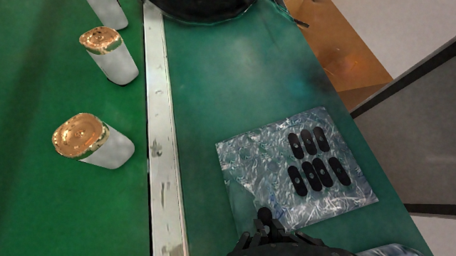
the black cover plate located at column 293, row 140 side-to-side offset from the gripper axis	right: 6 cm
lateral move to align with the white canister located at column 77, row 143	left: 21 cm
approach-axis distance from fingertips to the black cover plate located at column 293, row 140	7 cm
Wrist image vertical direction from the gripper axis for the clear plastic sheet located at column 261, row 163	up
jaw tips to the white canister located at column 77, row 143 forward along the gripper's pointing direction	1 cm
fingertip approach offset of the clear plastic sheet located at column 261, row 163	6 cm
